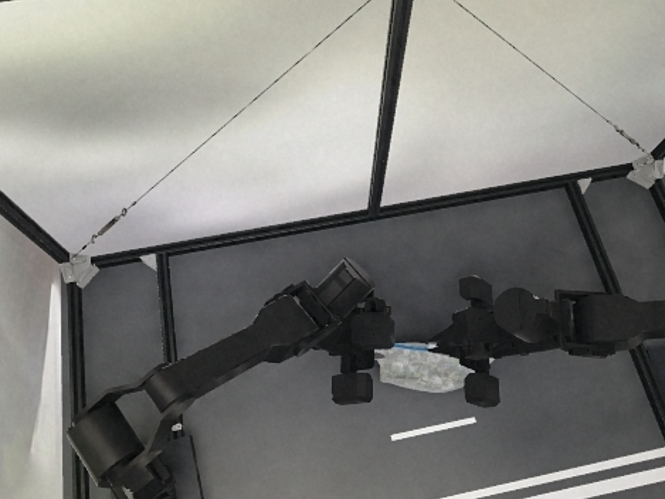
In this image, the depth of the spot at pixel (58, 245) is roughly 1055 mm.
When the spot at pixel (475, 356) and the spot at pixel (221, 234) are compared by distance to the camera, the closer is the spot at pixel (475, 356).
The range from the camera to the spot at pixel (647, 389) is 1046 mm.
